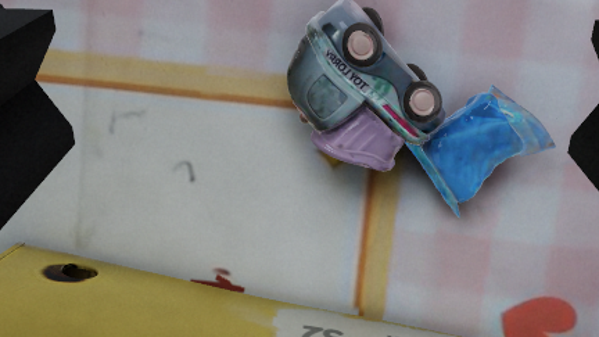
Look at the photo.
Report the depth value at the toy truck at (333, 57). Roughly 20.9cm.
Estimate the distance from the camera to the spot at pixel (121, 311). 23.6cm, roughly.
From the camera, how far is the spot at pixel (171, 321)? Around 23.8cm.
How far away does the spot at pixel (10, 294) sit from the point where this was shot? The spot at pixel (10, 294) sits about 22.8cm away.
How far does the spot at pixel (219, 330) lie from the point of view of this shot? 23.9cm.
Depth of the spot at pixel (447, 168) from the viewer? It's about 23.5cm away.
